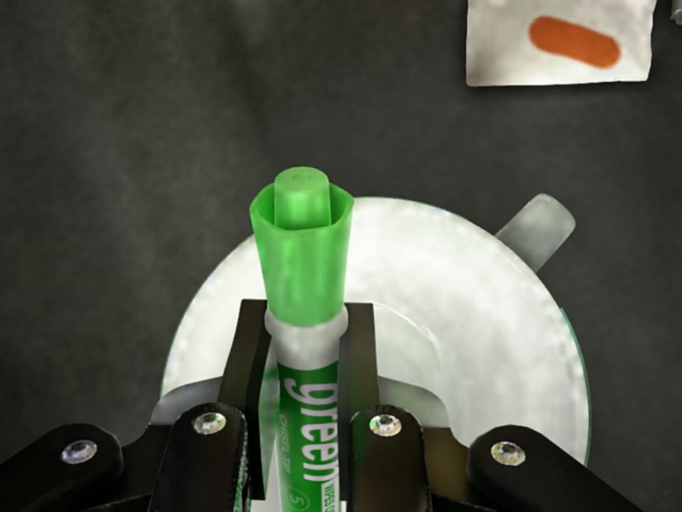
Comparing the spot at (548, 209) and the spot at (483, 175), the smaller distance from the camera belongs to the spot at (548, 209).
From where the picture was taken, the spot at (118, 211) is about 30 cm away.
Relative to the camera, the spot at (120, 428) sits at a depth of 28 cm.
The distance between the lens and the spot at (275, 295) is 13 cm.
